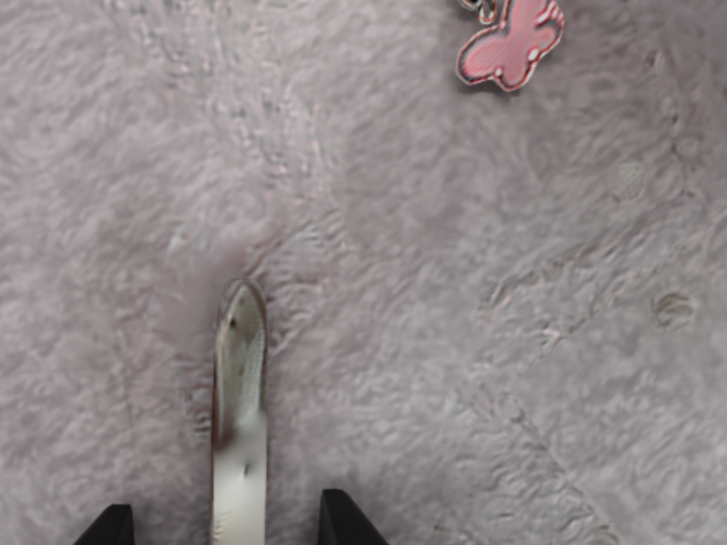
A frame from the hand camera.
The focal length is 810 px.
how far should the hand go to the side and up or down to be in front of the pink butterfly pendant seen at (501,45)
=> Jog 34 mm to the right and 61 mm up.
If I wanted my jaws lined up with the surface at (503,5), how far would I slide sideways?
=> Looks like 35 mm to the right.
What two moves in the plane perpendicular to the gripper's axis would put the TCP in line with the surface at (408,389)?
=> The offset is 25 mm to the right and 18 mm up.
State the gripper-frame displacement from the fingertips to the surface at (83,312).
=> 19 mm to the left, 28 mm up and 11 mm forward to get there.
